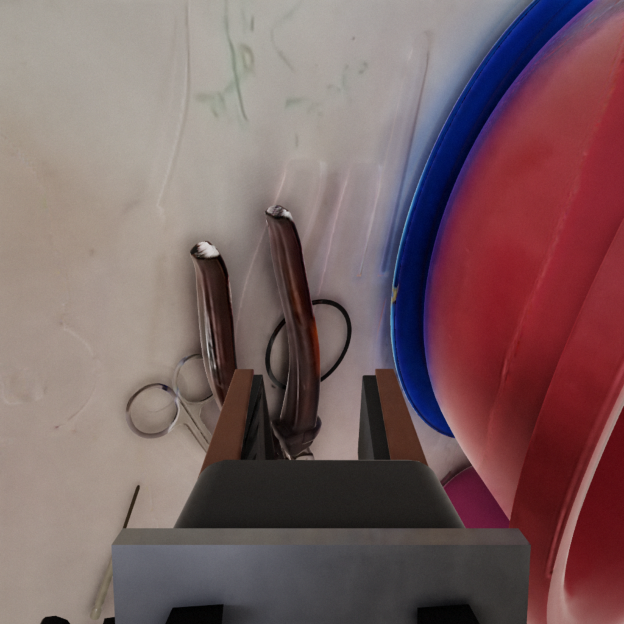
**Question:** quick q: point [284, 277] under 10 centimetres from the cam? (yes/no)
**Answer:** no

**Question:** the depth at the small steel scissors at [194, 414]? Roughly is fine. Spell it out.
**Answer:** twenty-one centimetres

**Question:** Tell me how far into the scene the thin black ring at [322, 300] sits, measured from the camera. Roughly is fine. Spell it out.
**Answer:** twenty-three centimetres

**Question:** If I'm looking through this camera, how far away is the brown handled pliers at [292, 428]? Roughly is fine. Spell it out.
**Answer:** twenty-three centimetres

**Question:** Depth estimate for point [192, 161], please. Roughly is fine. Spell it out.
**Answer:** seventeen centimetres

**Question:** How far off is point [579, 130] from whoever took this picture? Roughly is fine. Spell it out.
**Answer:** fifteen centimetres

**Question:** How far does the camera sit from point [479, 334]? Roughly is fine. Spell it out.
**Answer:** eighteen centimetres

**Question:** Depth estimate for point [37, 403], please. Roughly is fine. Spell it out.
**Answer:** eighteen centimetres

